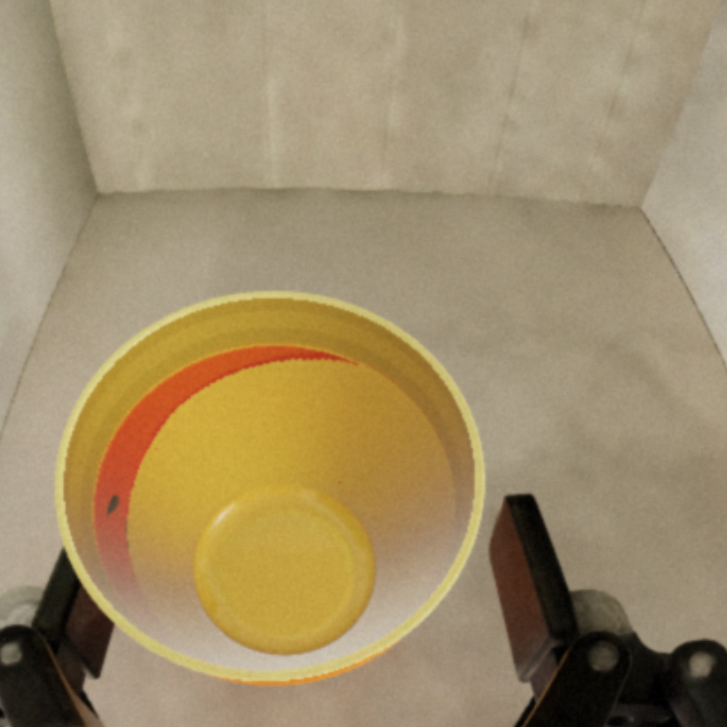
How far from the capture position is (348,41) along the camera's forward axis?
0.228 m

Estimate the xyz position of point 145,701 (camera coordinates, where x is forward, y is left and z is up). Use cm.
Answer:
(14.1, 6.7, -11.0)

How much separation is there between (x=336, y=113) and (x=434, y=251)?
0.291 ft

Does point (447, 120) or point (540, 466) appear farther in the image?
point (447, 120)

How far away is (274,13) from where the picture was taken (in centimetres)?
21.3

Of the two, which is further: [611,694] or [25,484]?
[25,484]

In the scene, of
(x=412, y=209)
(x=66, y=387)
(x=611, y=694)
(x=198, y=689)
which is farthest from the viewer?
(x=412, y=209)

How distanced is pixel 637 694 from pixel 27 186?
0.892ft

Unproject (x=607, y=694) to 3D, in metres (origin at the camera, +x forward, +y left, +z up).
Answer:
(0.071, -0.040, -0.054)

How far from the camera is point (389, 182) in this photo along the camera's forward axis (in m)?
0.299

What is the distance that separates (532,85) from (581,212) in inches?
3.56

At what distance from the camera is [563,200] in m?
0.313

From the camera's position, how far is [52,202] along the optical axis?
0.746ft

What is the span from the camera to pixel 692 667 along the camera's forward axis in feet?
0.238

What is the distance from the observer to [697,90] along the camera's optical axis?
0.240 m

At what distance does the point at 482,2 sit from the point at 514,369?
6.80 inches

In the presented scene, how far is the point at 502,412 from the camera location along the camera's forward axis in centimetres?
21.9
